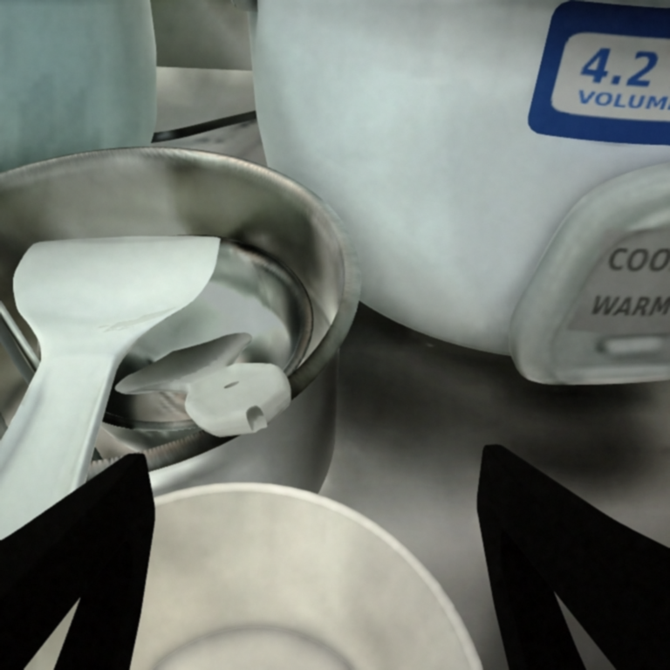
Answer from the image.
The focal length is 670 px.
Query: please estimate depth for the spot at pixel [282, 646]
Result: Roughly 25.5 centimetres.
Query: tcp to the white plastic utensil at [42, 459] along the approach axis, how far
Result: Roughly 6.8 centimetres.
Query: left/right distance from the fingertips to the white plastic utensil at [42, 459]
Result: Left 8.1 centimetres.
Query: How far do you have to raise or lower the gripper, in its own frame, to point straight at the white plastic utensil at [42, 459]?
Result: Down 5.0 centimetres.
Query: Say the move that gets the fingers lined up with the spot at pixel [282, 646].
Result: Left 1.5 centimetres and down 15.0 centimetres.
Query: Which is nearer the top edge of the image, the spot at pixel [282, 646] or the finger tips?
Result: The finger tips.
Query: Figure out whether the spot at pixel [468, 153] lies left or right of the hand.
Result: Right.
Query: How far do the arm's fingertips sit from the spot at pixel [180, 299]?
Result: Roughly 19.2 centimetres.
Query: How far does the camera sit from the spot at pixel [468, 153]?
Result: Roughly 26.8 centimetres.
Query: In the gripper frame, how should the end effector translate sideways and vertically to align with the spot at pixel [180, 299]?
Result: Left 5.9 centimetres and down 5.0 centimetres.
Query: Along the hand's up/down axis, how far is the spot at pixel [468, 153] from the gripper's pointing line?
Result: Up 1.2 centimetres.
